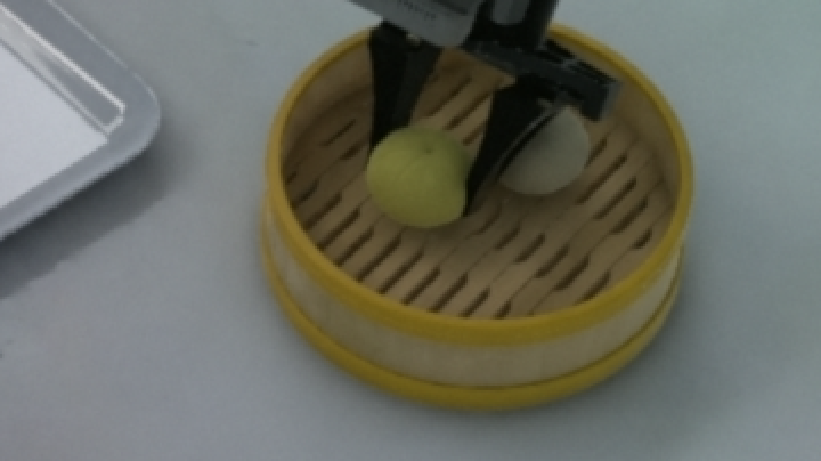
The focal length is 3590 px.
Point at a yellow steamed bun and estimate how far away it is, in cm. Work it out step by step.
Pixel: (427, 195)
Endpoints: (408, 223), (428, 125)
Span in the image = √((428 − 408)² + (223 − 125)²) = 100 px
Physical span ≈ 5.0 cm
Depth = focal length × physical span ÷ span in the image = 3590 × 5.0 ÷ 100 = 179.5 cm
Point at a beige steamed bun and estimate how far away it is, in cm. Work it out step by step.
Pixel: (557, 140)
Endpoints: (521, 191), (583, 129)
Span in the image = √((583 − 521)² + (191 − 129)²) = 88 px
Physical span ≈ 4.4 cm
Depth = focal length × physical span ÷ span in the image = 3590 × 4.4 ÷ 88 = 179.5 cm
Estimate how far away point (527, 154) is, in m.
1.782
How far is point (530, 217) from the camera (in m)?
1.797
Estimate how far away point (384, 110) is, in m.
1.765
